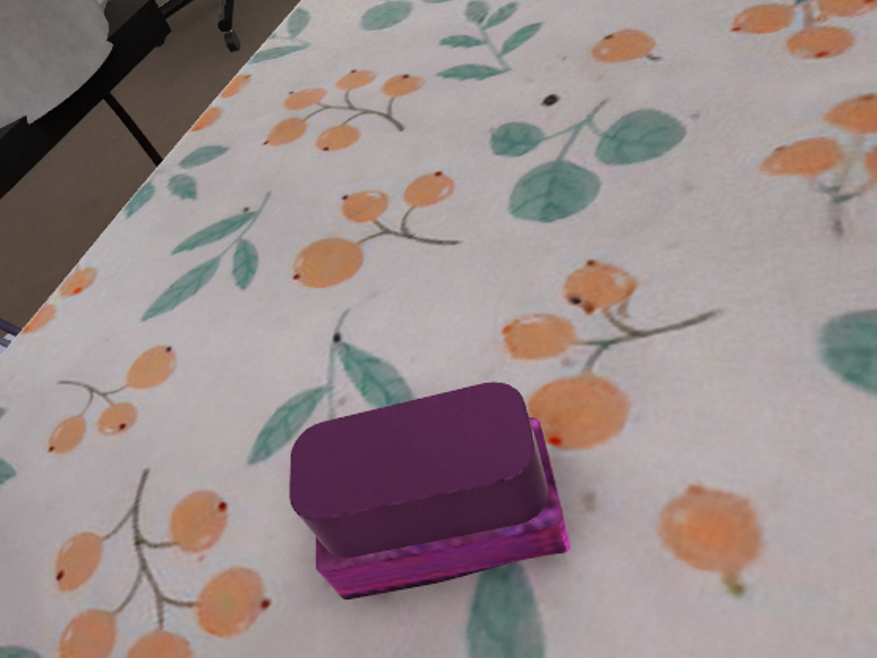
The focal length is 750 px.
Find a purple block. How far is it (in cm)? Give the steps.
Location: (411, 491)
Opposite edges: (303, 520), (549, 461)
Span in the image = sqrt((549 - 303)**2 + (520 - 461)**2) = 253 px
Real span ~ 6.4 cm
Depth = focal length * real span / span in the image = 750 * 6.4 / 253 = 19.0 cm
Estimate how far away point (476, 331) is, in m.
0.248
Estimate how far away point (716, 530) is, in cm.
18.5
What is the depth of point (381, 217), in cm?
30.5
